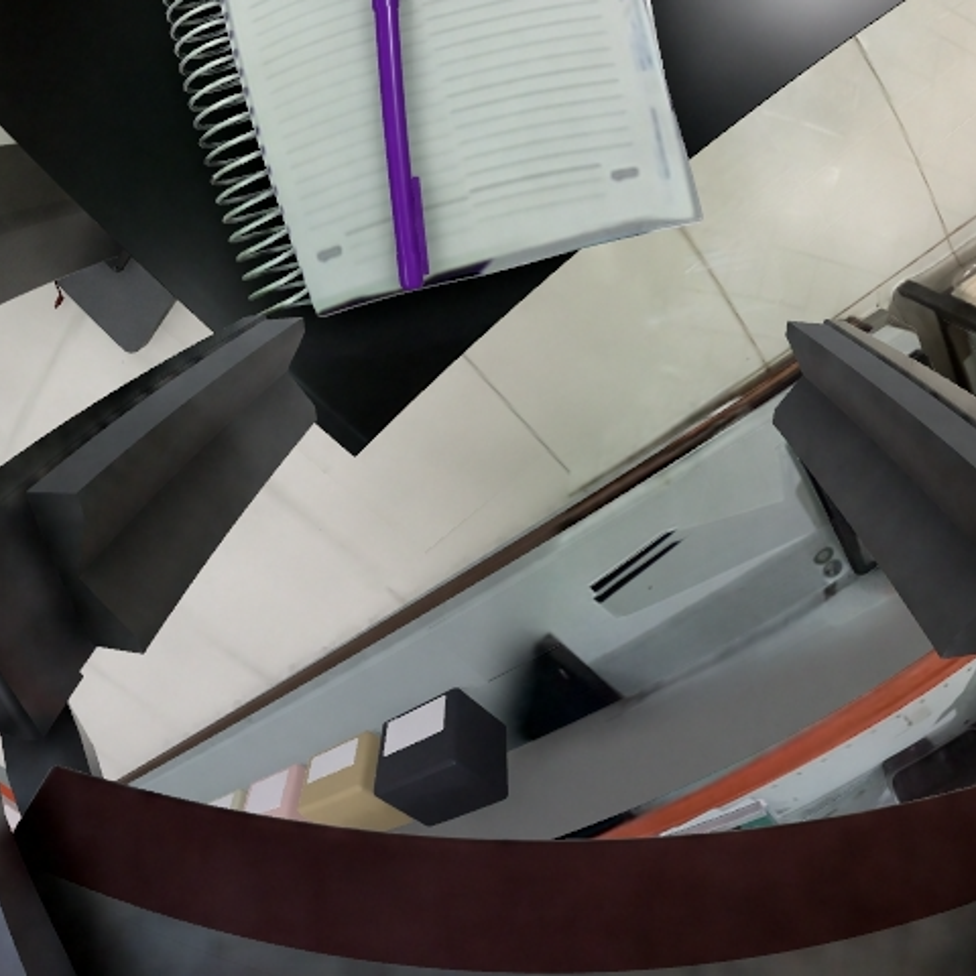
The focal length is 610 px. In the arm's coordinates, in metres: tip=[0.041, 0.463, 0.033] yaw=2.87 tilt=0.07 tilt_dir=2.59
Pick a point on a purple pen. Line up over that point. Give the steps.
Purple pen: pixel (401, 196)
Where the gripper would land: (527, 257)
Gap right in the image ≈ -0.042 m
Gap up in the image ≈ 0.025 m
Image right, in the arm's axes = (cos(yaw), sin(yaw)) = (cos(2.87), sin(2.87)) = (-0.963, 0.268)
Image up, in the arm's axes = (-sin(yaw), cos(yaw)) = (-0.268, -0.963)
Move = gap right * image right + gap up * image up = -0.042 * (-0.963, 0.268) + 0.025 * (-0.268, -0.963) = (0.034, -0.035) m
Target = tip + move = (0.041, 0.463) + (0.034, -0.035) = (0.075, 0.428) m
Distance to move = sqrt(0.034^2 + (-0.035)^2) = 0.049 m
Lined up before the move (within 0.02 m)? 0.049 >= 0.02, so no
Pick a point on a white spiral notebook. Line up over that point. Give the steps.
White spiral notebook: pixel (535, 112)
Where the gripper would land: (527, 257)
Gap right in the image ≈ 0.003 m
Gap up in the image ≈ 0.053 m
Image right, in the arm's axes = (cos(yaw), sin(yaw)) = (cos(2.87), sin(2.87)) = (-0.963, 0.268)
Image up, in the arm's axes = (-sin(yaw), cos(yaw)) = (-0.268, -0.963)
Move = gap right * image right + gap up * image up = 0.003 * (-0.963, 0.268) + 0.053 * (-0.268, -0.963) = (-0.017, -0.050) m
Target = tip + move = (0.041, 0.463) + (-0.017, -0.050) = (0.024, 0.413) m
Distance to move = sqrt((-0.017)^2 + (-0.050)^2) = 0.053 m
Lined up before the move (within 0.02 m)? 0.053 >= 0.02, so no
